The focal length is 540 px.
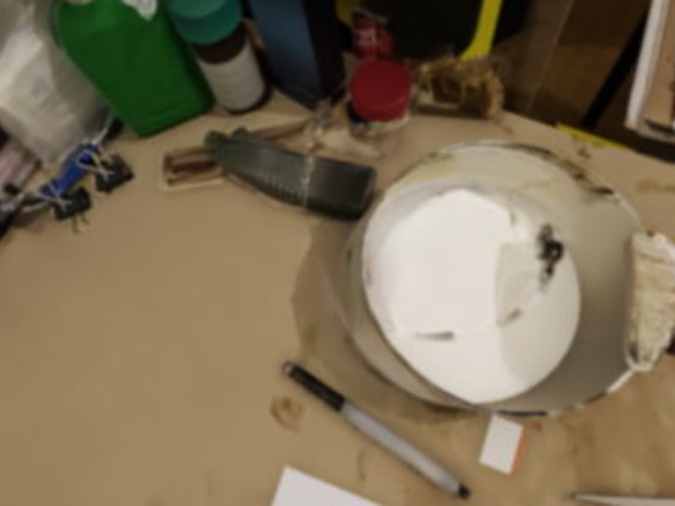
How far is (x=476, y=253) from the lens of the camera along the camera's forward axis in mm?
351

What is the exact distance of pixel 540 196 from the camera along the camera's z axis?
34.5cm

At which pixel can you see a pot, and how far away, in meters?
[515, 229], 0.355 meters

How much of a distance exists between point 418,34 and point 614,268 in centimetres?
17.8

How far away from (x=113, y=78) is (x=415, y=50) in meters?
0.200

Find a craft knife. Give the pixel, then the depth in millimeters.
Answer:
[319,185], 377 millimeters

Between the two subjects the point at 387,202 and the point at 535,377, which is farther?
the point at 387,202

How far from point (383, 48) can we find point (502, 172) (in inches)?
4.39

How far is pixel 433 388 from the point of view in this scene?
0.893 ft

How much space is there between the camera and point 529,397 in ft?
1.002

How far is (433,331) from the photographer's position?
1.106ft

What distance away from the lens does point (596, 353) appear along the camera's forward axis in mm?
301

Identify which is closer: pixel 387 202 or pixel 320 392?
pixel 320 392

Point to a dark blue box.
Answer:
[296,54]

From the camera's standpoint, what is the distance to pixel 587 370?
296 millimetres

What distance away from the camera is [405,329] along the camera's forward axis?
1.111 feet

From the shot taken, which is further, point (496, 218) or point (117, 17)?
point (496, 218)

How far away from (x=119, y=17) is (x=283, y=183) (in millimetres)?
145

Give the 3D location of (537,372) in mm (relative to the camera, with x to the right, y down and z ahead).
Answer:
(117, 70, 325)

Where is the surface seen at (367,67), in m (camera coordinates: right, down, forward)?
(0.019, -0.120, 0.349)
